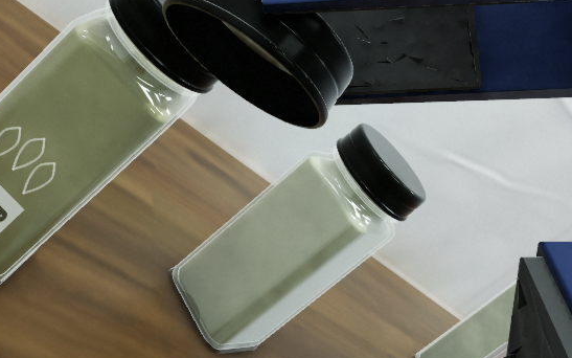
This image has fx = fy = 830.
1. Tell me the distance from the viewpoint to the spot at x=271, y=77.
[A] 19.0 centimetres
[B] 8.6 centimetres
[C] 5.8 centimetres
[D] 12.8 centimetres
A
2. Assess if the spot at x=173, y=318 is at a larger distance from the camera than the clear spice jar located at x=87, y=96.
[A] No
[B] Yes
B
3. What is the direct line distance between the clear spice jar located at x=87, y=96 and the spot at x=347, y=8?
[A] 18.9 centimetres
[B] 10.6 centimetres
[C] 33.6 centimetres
B
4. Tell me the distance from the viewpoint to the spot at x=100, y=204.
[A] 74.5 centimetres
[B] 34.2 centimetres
B
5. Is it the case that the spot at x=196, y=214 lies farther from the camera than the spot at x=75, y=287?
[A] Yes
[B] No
A
